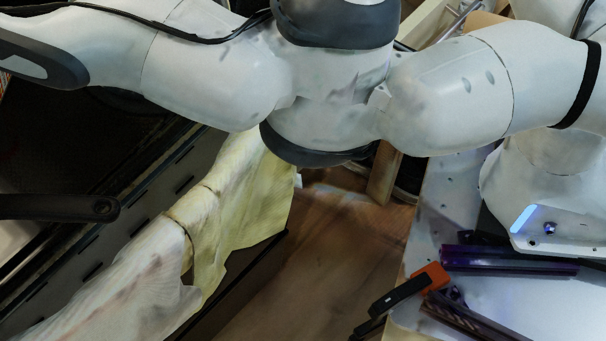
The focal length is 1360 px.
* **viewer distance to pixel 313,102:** 4.2 feet
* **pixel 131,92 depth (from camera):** 5.5 feet
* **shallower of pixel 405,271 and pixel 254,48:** Pixel 254,48
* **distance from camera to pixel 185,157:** 5.6 feet
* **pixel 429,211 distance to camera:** 5.8 feet
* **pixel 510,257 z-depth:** 5.6 feet
